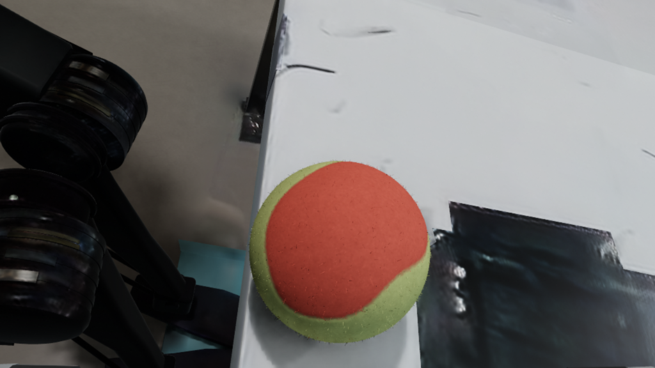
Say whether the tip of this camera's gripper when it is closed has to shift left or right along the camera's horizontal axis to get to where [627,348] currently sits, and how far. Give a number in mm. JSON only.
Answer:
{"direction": "right", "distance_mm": 146}

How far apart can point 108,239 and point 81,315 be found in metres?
0.26

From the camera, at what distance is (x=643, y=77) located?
39.4 cm

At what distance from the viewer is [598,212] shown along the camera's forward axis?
0.990 ft

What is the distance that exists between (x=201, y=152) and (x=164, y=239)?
221 millimetres

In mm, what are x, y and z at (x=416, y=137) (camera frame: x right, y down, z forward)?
(48, -26, 289)

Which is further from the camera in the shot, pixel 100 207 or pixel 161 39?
pixel 161 39

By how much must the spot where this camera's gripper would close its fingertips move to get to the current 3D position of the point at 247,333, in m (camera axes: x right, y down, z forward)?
(-0.030, 0.021, 0.115)

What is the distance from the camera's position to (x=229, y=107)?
123.2cm

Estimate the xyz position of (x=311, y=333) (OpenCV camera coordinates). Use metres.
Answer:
(-0.005, 0.051, 0.180)

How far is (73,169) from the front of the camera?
51.2 centimetres

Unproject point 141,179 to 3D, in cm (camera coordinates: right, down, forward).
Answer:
(-37.5, -0.8, 106.6)

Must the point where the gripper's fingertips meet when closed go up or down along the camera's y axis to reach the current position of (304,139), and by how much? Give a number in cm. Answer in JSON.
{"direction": "up", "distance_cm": 5.9}

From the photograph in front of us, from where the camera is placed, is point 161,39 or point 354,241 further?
point 161,39

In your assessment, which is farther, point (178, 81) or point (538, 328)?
point (178, 81)

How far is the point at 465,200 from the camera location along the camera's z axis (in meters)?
0.28

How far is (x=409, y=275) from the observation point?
6.87 inches

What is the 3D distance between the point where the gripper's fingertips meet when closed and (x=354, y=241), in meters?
0.08

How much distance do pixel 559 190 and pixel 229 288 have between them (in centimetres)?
74.4

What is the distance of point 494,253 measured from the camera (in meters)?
0.26

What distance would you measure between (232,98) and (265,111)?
983 millimetres

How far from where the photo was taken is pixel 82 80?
500 mm

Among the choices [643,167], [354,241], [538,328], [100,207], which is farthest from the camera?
[100,207]

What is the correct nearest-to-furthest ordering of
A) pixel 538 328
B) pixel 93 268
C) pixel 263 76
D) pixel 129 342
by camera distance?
pixel 538 328 → pixel 93 268 → pixel 129 342 → pixel 263 76

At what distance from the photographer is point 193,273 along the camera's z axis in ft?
3.11

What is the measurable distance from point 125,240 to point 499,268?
518 millimetres
